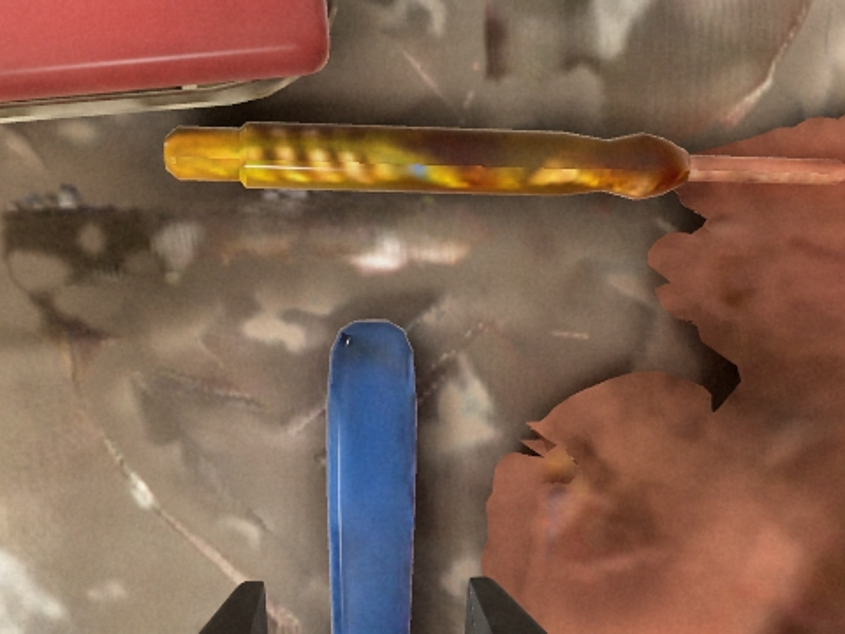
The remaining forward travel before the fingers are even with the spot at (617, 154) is 5 centimeters.
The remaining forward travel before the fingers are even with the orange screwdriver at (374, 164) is 5 centimeters.
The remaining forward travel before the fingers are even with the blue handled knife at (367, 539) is 4 centimeters.
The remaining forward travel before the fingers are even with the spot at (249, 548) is 4 centimeters.
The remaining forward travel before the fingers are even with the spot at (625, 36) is 7 centimeters.
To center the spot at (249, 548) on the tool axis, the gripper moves 2 centimeters to the left and 2 centimeters down.
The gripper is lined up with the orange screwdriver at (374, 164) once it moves 0 centimeters to the right and 5 centimeters up.
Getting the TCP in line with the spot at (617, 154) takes 4 centimeters to the right and 5 centimeters up.
